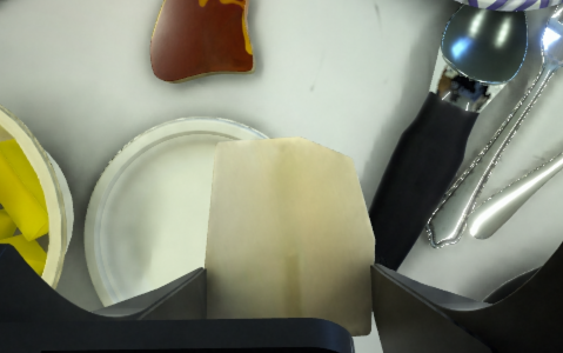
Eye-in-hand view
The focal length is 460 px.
### Tell me: the silver fork at column 561, row 47 or point column 78, row 240, which is nearer the camera? Return JSON.
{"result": "silver fork at column 561, row 47"}

### How do point column 55, row 52 and the ice cream scoop at column 408, row 178 compare, which is closer to the camera? Return JSON.
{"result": "ice cream scoop at column 408, row 178"}

### Point column 94, row 13 — depth, in cm? A rough figure will do. Return JSON.
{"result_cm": 29}

